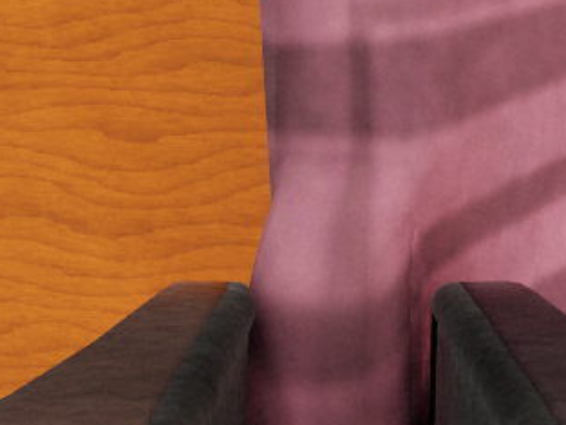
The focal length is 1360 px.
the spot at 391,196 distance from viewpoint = 0.10 m
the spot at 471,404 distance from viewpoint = 0.08 m
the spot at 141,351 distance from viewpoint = 0.08 m
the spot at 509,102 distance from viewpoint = 0.11 m
